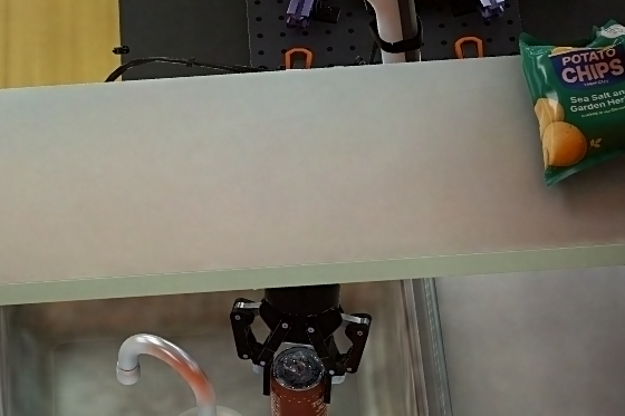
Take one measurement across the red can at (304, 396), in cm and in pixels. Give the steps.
Physical size ~ 5.3 cm
Edge pixels: (271, 396), (323, 396)
Apparent size = 323 - 271 = 52 px
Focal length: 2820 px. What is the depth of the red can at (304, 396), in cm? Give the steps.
Distance = focal length * physical size / apparent size = 2820 * 5.3 / 52 = 287.4 cm
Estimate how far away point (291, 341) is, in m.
2.813
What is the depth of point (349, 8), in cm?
317.4
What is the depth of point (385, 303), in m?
2.993
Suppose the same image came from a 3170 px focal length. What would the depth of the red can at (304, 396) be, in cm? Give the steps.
Distance = focal length * physical size / apparent size = 3170 * 5.3 / 52 = 323.1 cm
